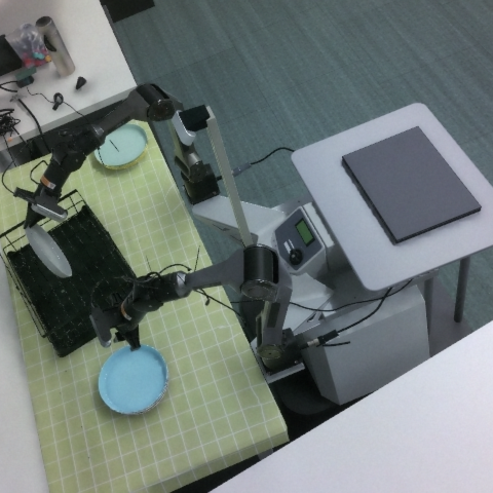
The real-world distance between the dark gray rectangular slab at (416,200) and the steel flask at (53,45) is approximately 1.4 m.
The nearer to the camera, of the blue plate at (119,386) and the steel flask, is the blue plate.
